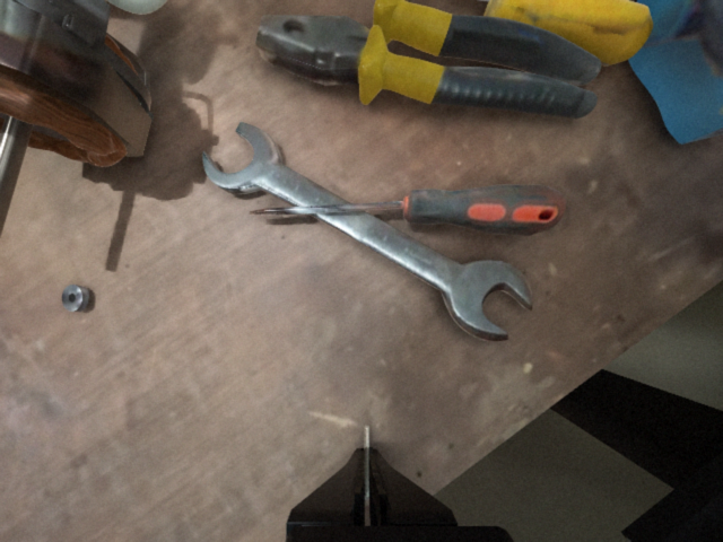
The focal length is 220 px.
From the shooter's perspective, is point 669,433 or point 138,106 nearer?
point 138,106

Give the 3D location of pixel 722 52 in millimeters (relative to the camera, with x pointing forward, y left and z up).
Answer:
(125, -202, 123)

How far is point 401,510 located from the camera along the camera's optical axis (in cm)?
7.4

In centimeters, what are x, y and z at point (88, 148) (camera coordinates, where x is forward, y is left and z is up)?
(11.8, 14.5, 6.5)

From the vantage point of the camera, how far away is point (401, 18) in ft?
0.459

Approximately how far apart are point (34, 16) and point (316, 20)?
129 mm

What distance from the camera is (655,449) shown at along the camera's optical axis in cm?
18.5

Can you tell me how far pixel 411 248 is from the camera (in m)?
0.142

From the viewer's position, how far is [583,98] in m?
0.142

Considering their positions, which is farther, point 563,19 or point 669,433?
point 669,433

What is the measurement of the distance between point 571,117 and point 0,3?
29.0cm

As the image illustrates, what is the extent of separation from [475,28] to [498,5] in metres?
0.031

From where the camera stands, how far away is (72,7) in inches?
3.84

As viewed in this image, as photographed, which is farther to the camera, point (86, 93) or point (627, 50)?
point (627, 50)

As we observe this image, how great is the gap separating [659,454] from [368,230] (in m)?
0.303

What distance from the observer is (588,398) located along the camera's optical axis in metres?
0.246

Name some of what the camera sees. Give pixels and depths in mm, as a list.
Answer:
- yellow handled pliers (319, 59): 140 mm
- small metal fastener (76, 302): 143 mm
- steel open-end spanner (456, 285): 140 mm
- screwdriver (526, 200): 119 mm

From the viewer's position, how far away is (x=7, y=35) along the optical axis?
3.38 inches
